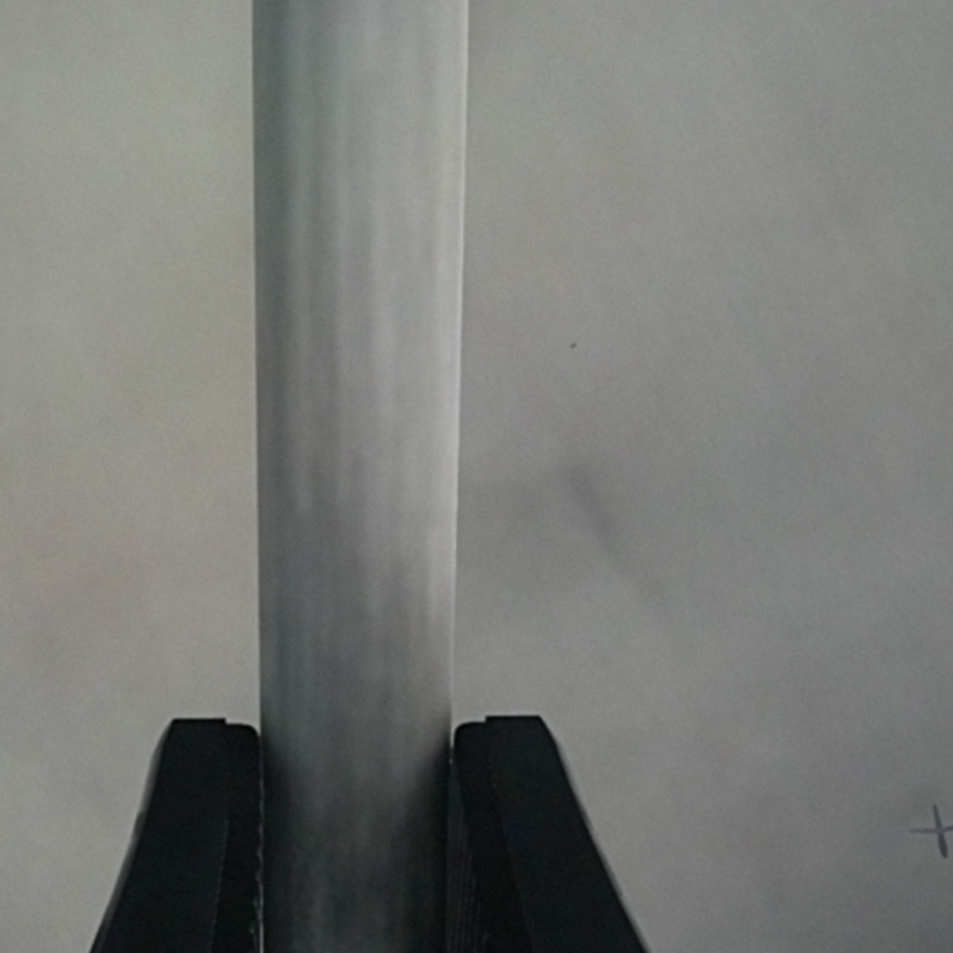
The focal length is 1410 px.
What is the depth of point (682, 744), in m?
0.232
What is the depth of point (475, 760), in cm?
9.9
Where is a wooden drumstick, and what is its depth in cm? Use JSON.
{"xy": [329, 123], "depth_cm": 8.8}
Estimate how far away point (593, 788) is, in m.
0.234
